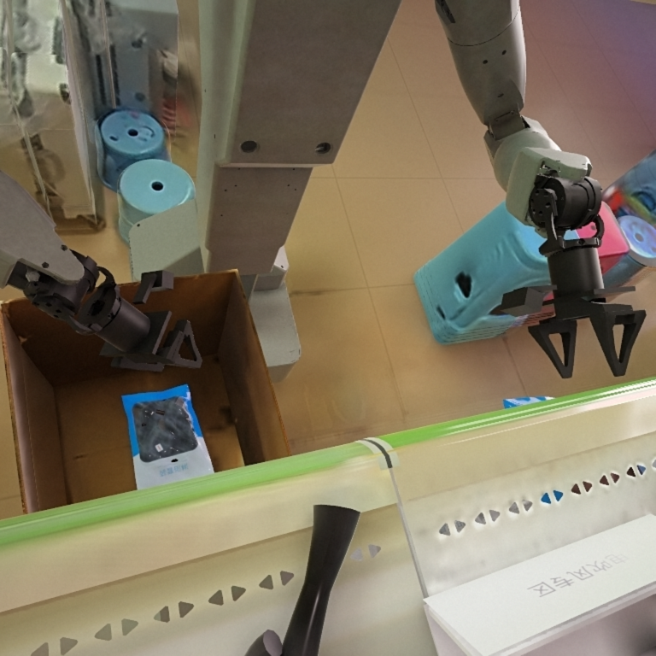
farther from lens, the spot at pixel (16, 77) or the spot at pixel (566, 621): the spot at pixel (16, 77)
the spot at pixel (88, 114) range from camera: 191.3 centimeters
the black curved handle at (303, 634) distance to camera: 22.2 centimeters
